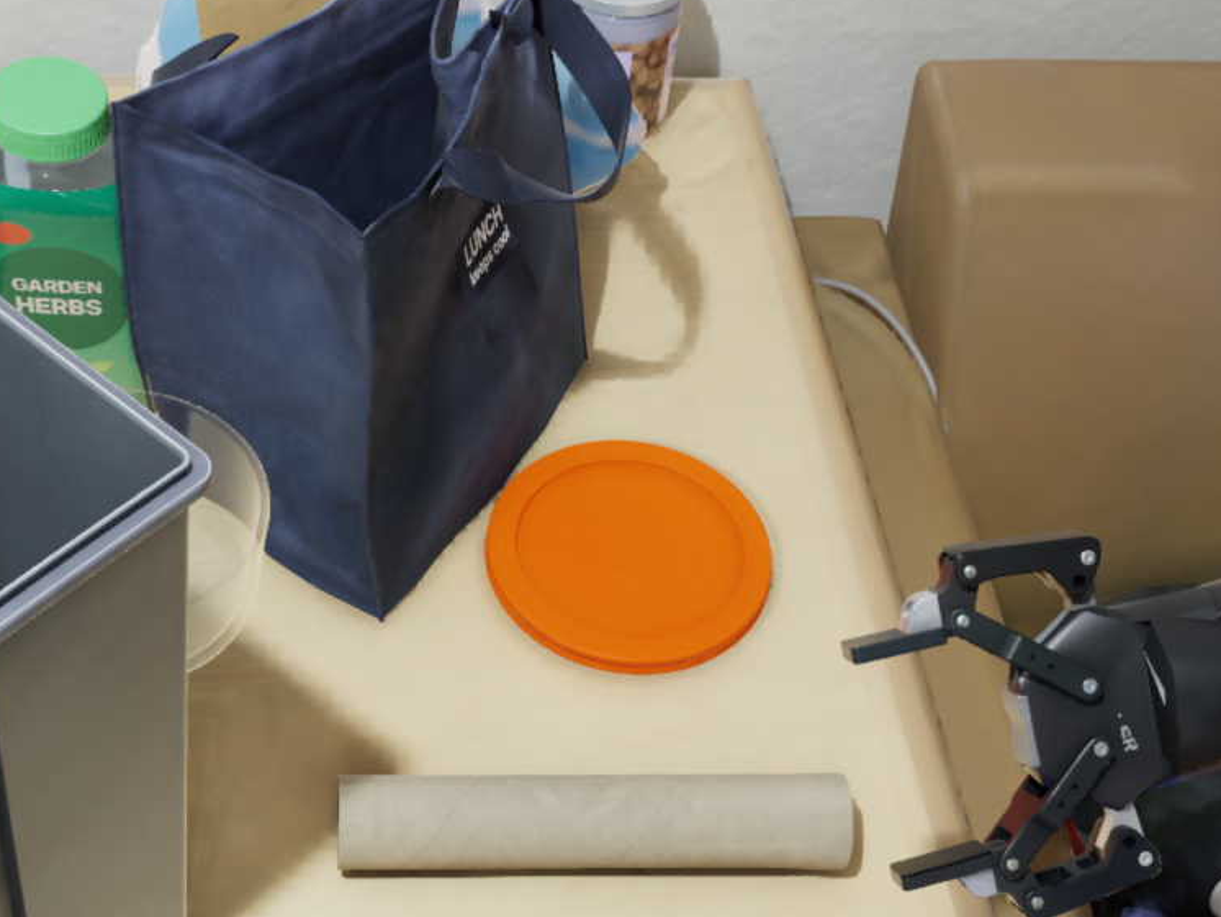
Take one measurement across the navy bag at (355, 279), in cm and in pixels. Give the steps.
Real size ≈ 27.6 cm
Edge pixels: (191, 403), (627, 77)
Size in the image = √((627 − 191)² + (403 − 77)²) = 544 px
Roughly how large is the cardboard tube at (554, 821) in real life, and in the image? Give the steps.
Real size ≈ 25.1 cm
Edge pixels: (337, 821), (852, 821)
Size in the image = 852 − 337 = 515 px
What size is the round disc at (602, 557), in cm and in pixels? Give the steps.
Real size ≈ 15.7 cm
Edge pixels: (484, 557), (770, 557)
Size in the image = 770 − 484 = 286 px
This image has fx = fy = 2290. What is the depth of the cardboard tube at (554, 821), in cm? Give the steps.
Depth = focal length × real size ÷ size in the image = 2290 × 25.1 ÷ 515 = 111.6 cm
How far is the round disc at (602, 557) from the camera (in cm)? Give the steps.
Depth = focal length × real size ÷ size in the image = 2290 × 15.7 ÷ 286 = 125.7 cm
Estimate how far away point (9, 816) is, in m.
0.85
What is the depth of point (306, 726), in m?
1.17
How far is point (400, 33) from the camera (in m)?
1.19
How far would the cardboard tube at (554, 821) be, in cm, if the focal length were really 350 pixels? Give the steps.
Depth = focal length × real size ÷ size in the image = 350 × 25.1 ÷ 515 = 17.1 cm
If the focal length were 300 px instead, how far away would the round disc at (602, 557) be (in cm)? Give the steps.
Depth = focal length × real size ÷ size in the image = 300 × 15.7 ÷ 286 = 16.5 cm
